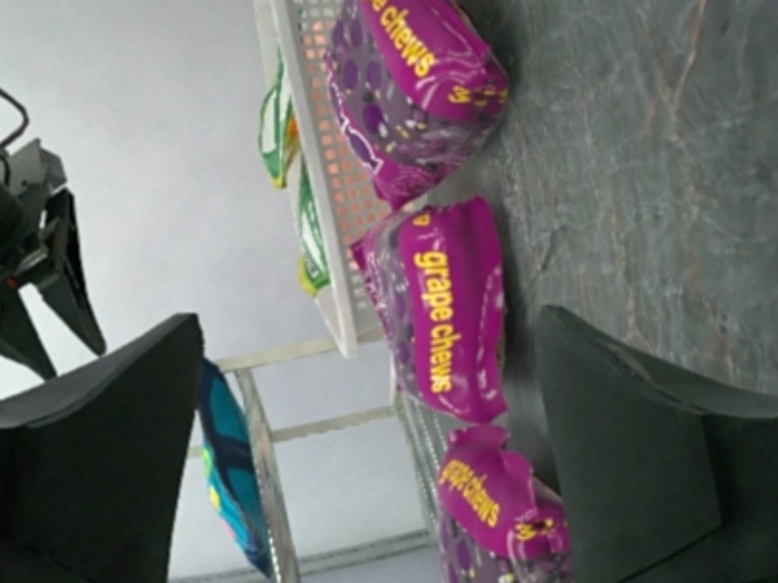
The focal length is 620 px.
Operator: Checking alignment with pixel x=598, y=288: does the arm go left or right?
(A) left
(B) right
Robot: (B)
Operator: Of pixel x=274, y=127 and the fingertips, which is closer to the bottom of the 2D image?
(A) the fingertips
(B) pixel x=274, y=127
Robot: (A)
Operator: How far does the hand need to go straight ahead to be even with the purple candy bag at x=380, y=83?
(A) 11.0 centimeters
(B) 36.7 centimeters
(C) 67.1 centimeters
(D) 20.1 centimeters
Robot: (D)
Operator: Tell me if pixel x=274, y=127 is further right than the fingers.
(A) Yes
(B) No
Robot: (B)
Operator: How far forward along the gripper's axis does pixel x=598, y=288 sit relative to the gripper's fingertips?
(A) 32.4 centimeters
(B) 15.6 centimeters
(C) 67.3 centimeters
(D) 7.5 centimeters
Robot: (D)
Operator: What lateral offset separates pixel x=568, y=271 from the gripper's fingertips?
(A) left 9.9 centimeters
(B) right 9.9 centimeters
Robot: (B)
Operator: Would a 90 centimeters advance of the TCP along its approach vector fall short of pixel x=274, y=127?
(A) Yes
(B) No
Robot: (B)
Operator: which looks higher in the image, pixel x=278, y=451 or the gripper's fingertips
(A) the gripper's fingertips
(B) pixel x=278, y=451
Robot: (A)
